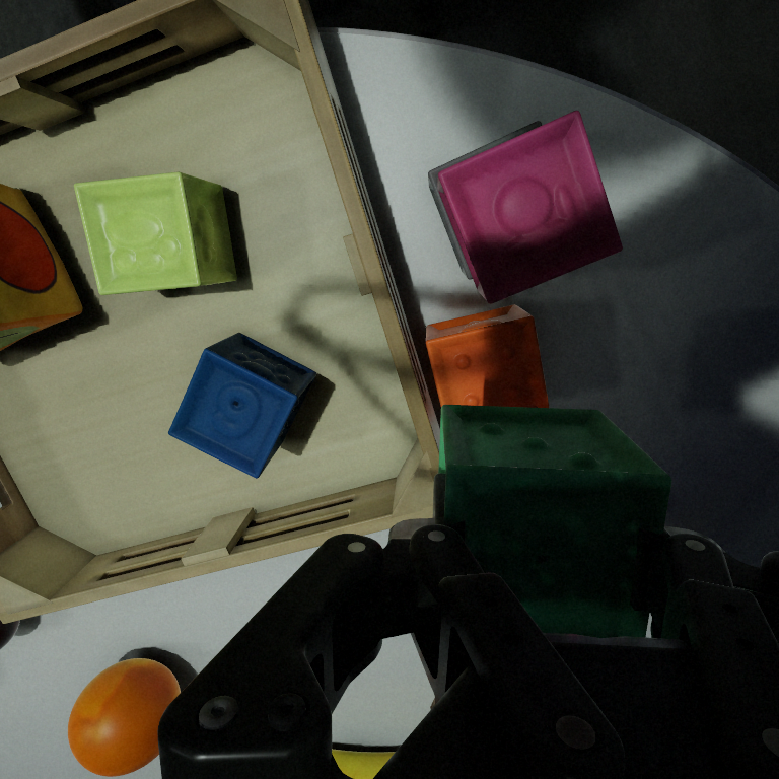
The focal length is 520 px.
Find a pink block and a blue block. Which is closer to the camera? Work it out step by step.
Pink block: pixel (504, 231), depth ≈ 19.9 cm
Blue block: pixel (240, 410), depth ≈ 27.5 cm
Comparison: 19.9 < 27.5
Closer to the camera: pink block
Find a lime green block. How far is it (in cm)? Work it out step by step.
Location: (180, 221)
Endpoints: (86, 240), (228, 224)
Span in pixels = √((228 − 86)² + (240 − 224)²) = 143 px
Real span ≈ 7.3 cm
Depth = focal length × real span ÷ span in pixels = 520 × 7.3 ÷ 143 = 26.5 cm
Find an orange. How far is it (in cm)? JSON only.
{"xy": [108, 711], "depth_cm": 34.1}
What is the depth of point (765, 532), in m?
0.336
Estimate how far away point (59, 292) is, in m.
0.293
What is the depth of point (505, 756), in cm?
6.9
